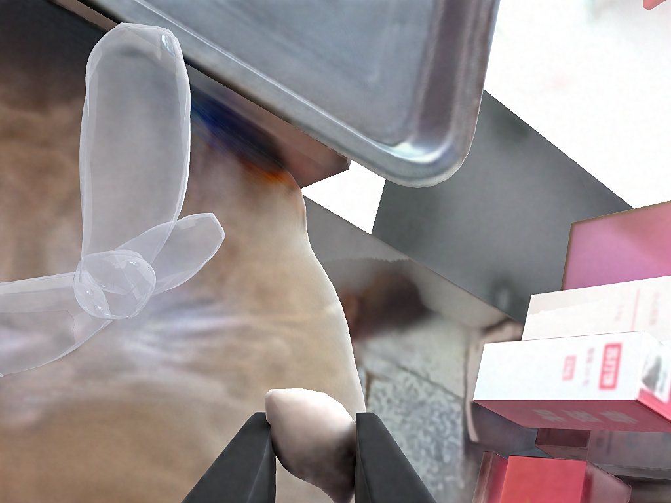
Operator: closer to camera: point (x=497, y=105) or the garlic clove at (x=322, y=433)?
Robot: The garlic clove at (x=322, y=433)
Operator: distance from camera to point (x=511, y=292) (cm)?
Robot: Approximately 170.6 cm
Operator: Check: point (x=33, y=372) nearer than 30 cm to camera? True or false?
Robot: True
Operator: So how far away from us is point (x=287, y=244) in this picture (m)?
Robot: Approximately 0.336 m
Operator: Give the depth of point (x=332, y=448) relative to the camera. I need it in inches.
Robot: Approximately 4.2 in
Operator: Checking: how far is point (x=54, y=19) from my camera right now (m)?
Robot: Approximately 0.284 m
